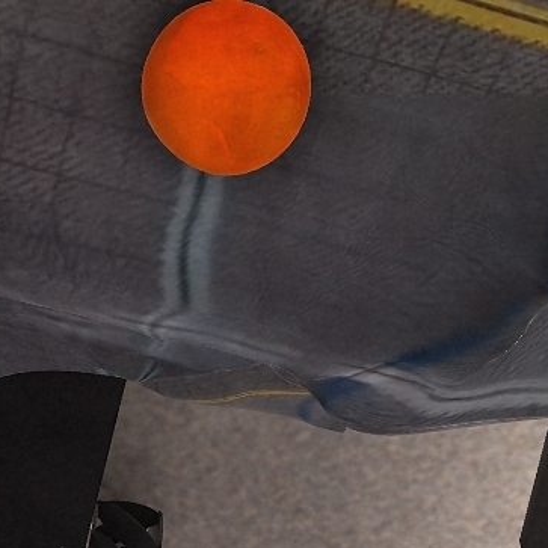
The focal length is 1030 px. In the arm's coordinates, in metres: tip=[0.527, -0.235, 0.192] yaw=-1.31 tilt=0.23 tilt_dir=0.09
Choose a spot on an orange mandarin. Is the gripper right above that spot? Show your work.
Orange mandarin: pixel (197, 101)
Where the gripper would land: (214, 156)
Error right in the image ≈ -0.005 m
Error up in the image ≈ 0.014 m
Image right, in the arm's axes = (cos(yaw), sin(yaw)) = (cos(-1.31), sin(-1.31)) = (0.258, -0.966)
Image up, in the arm's axes = (-sin(yaw), cos(yaw)) = (0.966, 0.258)
Move = error right × image right + error up × image up = -0.005 × (0.258, -0.966) + 0.014 × (0.966, 0.258) = (0.012, 0.008) m
Target = tip + move = (0.527, -0.235) + (0.012, 0.008) = (0.539, -0.227) m
Length of the move = √(0.012² + 0.008²) = 0.014 m
Lined up (within 0.02 m)? 0.014 < 0.02, so yes
